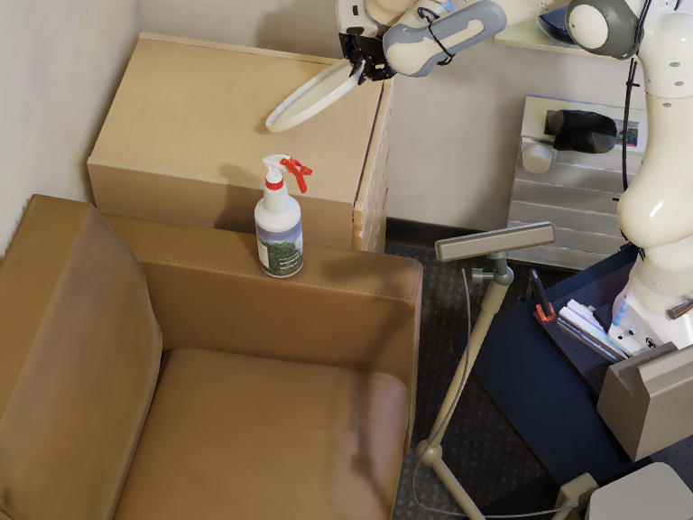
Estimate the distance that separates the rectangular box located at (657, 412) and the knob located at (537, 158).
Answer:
Around 0.92 metres, point to point.
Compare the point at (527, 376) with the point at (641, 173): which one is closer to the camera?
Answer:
The point at (641, 173) is closer.
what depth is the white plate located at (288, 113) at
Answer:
Roughly 2.65 metres.
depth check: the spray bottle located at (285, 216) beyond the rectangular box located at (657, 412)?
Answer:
yes
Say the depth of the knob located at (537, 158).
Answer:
Its depth is about 2.85 metres.
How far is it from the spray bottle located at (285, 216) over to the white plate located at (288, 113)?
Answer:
The distance is about 0.34 metres.
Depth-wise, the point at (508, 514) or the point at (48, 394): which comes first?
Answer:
The point at (48, 394) is nearer.
